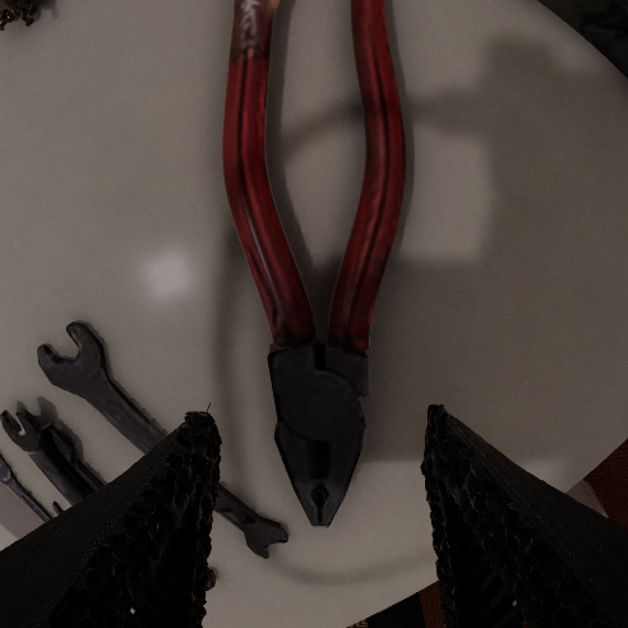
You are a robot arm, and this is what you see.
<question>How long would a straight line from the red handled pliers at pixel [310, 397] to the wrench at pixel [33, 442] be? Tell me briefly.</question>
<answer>About 12.0 centimeters.</answer>
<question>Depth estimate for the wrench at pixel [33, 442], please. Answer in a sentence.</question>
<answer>The camera is 13.4 centimeters from the wrench at pixel [33, 442].</answer>
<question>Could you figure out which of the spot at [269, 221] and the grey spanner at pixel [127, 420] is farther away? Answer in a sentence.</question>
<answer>The grey spanner at pixel [127, 420], it's more distant.</answer>
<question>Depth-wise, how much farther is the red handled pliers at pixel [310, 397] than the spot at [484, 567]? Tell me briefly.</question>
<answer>Estimated 6.0 centimeters.</answer>
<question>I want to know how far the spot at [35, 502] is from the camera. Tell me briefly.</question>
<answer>Estimated at 15.7 centimeters.</answer>
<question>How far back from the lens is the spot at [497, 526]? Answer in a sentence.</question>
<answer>I'd say 5.3 centimeters.</answer>
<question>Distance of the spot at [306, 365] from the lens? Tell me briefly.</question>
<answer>12.1 centimeters or so.</answer>
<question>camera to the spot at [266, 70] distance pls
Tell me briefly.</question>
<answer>About 10.0 centimeters.</answer>
